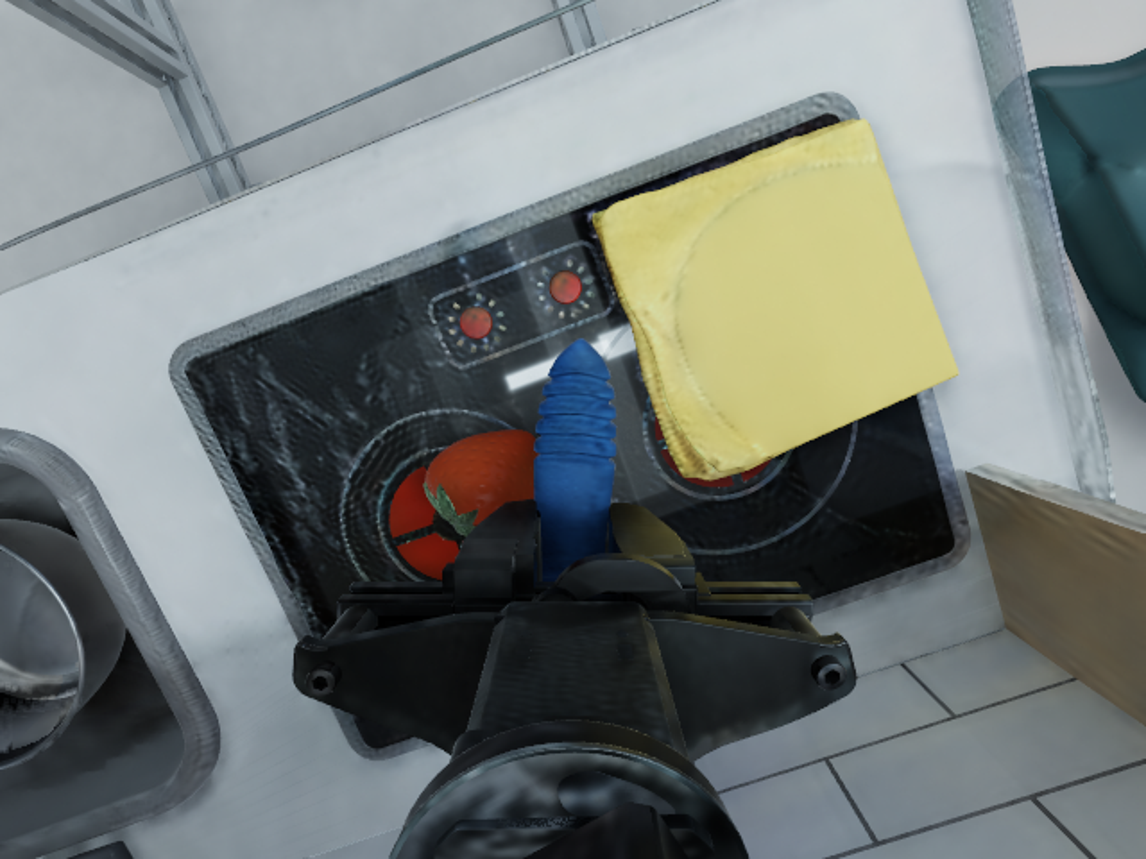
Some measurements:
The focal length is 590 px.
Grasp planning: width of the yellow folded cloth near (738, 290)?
10.6 centimeters

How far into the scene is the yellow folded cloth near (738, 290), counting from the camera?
21.6 centimeters

